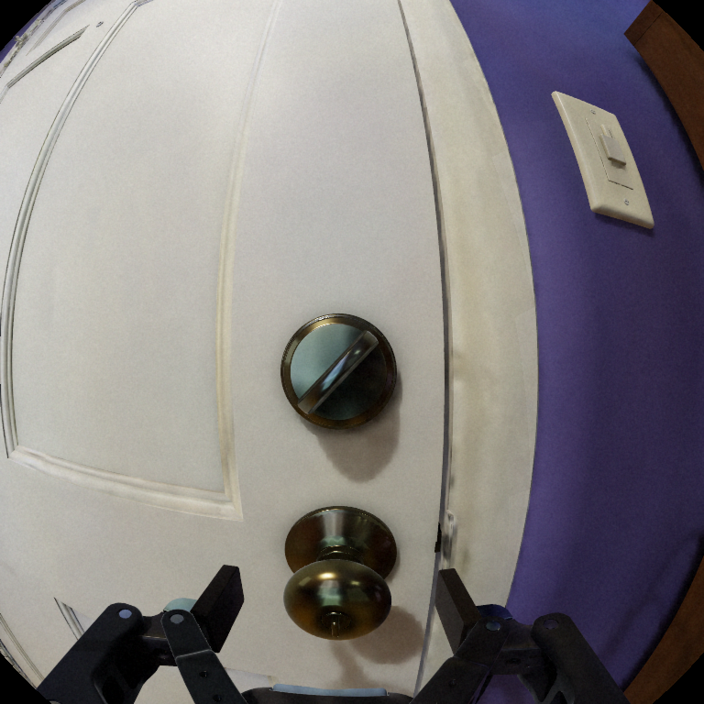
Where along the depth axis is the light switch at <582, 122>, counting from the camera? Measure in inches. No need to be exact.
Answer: 7 inches
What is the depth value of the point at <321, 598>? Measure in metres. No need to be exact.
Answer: 0.11 metres
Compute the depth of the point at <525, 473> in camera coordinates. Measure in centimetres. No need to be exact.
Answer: 15 centimetres
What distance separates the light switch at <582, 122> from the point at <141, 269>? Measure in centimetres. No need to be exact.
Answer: 37 centimetres
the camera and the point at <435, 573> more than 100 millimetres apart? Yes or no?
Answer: yes
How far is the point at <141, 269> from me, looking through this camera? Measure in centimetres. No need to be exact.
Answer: 19 centimetres
